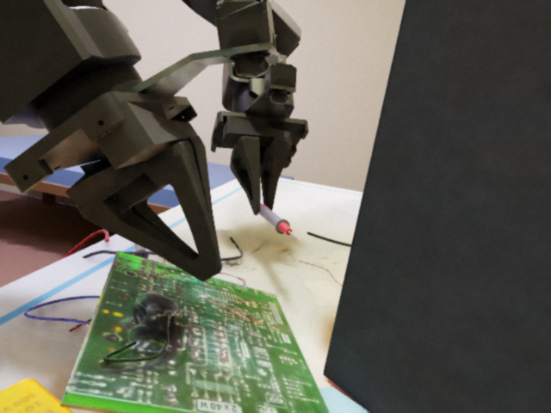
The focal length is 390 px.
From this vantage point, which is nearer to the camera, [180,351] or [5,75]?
[5,75]

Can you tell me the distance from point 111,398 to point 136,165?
10.6cm

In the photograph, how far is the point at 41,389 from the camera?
0.18 metres

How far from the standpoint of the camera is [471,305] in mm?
183

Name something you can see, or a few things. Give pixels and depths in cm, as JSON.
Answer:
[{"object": "grey multimeter probe", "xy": [281, 228], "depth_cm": 33.9}]

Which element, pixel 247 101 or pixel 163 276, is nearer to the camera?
pixel 163 276

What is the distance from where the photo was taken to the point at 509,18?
0.17m

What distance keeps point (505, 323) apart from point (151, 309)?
0.18 meters

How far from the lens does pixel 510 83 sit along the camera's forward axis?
166 millimetres

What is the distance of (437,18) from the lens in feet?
0.62

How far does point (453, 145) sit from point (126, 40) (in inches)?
6.78

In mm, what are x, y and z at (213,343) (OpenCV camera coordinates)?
(-36, 81, 229)

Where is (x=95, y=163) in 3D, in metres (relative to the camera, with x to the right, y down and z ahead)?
(-0.112, -0.027, 0.241)

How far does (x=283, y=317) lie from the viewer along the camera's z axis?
0.30 meters

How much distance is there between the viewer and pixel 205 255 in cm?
22.1

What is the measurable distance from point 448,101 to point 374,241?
3.31 inches

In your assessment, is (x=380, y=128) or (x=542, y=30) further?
(x=380, y=128)

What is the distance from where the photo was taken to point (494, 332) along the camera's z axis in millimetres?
176
